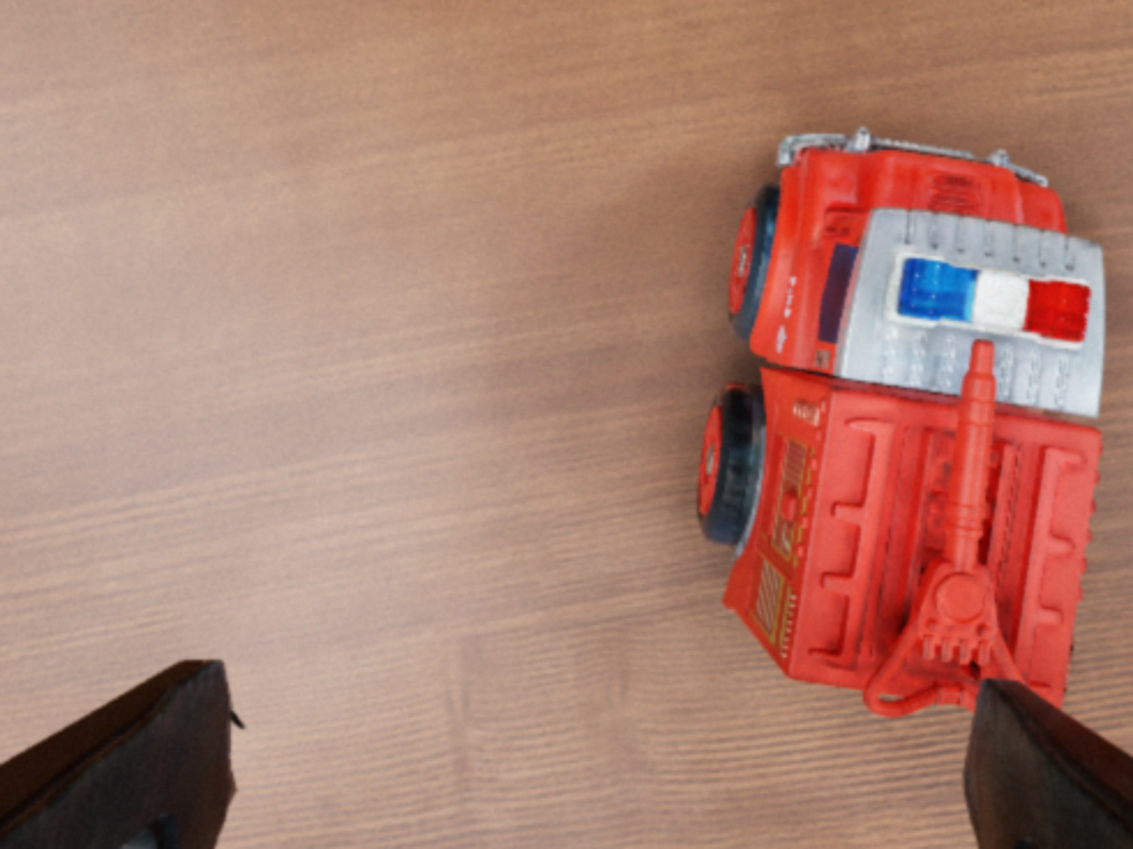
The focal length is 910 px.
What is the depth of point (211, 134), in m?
0.21
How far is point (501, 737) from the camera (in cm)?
20.6
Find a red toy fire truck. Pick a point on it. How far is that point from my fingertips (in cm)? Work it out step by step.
Where the fingertips would meet: at (589, 724), depth ≈ 9.1 cm
Red toy fire truck: at (905, 298), depth ≈ 13.5 cm
Ahead = object depth - fingertip depth = 13.5 - 9.1 = 4.4 cm
Right of the fingertips ≈ 4.6 cm
Down from the fingertips ≈ -4.2 cm
Straight-line distance = √(ahead² + right² + down²) = √(4.4² + 4.6² + (-4.2)²) = 7.6 cm
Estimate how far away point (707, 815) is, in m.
0.21
